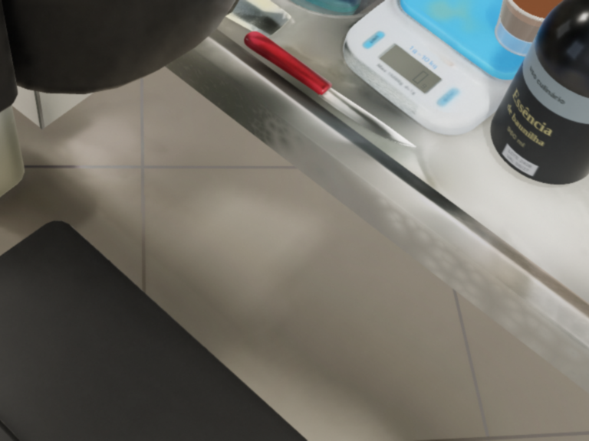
> Estimate the camera's range to the black bottle located at [560, 139]. (Unit: mm)
Approximately 689 millimetres
> How far away does the red handled knife located at [326, 91] sit from the point where this was shot (mm)?
Approximately 767 millimetres
> What is the distance between the camera and pixel [37, 59] (mm)?
Approximately 411 millimetres
> depth of pixel [55, 287]
(Unit: mm)
Approximately 1210 millimetres
> Camera-wise, pixel [2, 292] or pixel [346, 5], which is closer?
Pixel [346, 5]
> Would pixel [81, 23] be more than 800 millimetres from the camera in this shot?
No
